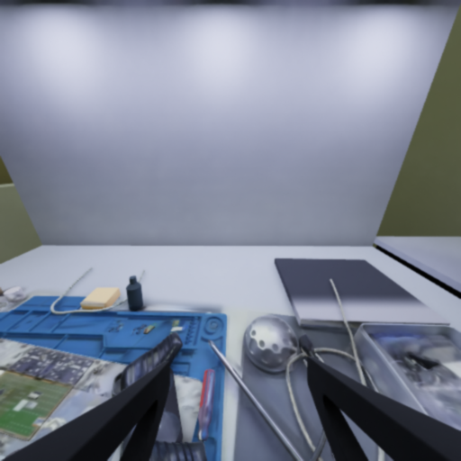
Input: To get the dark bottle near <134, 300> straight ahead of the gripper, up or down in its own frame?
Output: down
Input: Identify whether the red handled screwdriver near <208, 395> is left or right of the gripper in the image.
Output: left
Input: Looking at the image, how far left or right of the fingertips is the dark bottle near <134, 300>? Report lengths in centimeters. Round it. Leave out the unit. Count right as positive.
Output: -19
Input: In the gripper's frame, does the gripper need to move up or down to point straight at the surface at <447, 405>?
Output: down
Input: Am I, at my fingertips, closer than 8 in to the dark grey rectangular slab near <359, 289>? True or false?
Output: False
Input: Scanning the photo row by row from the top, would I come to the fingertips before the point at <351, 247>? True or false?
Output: False
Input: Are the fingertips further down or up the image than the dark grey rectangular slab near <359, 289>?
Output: Down
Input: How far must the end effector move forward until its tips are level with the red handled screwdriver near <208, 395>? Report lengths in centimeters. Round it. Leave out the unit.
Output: 11
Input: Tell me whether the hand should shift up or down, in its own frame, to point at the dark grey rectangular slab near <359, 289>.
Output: down
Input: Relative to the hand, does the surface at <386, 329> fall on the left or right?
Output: right
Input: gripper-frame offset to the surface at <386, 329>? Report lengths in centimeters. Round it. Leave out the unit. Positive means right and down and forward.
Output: [24, 8, 17]
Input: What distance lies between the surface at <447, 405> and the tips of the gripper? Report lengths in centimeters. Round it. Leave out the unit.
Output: 27
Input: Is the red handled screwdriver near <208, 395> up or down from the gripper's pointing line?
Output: down
